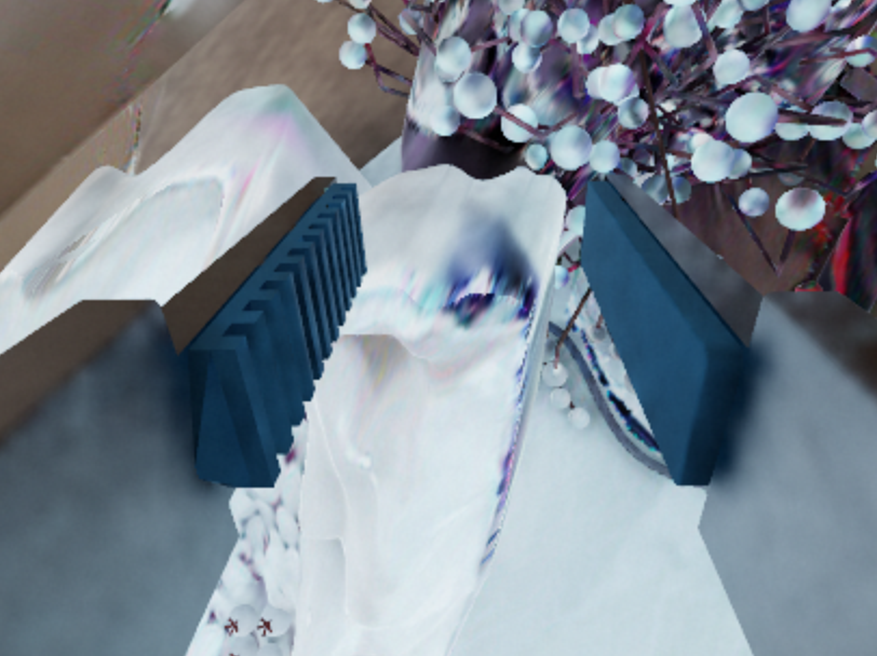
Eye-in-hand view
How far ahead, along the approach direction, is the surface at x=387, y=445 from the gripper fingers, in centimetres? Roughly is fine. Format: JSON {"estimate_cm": 5}
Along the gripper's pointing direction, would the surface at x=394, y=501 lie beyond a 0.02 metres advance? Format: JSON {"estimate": true}
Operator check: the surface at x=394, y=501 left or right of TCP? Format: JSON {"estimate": "left"}
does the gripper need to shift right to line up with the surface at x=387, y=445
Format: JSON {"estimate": false}
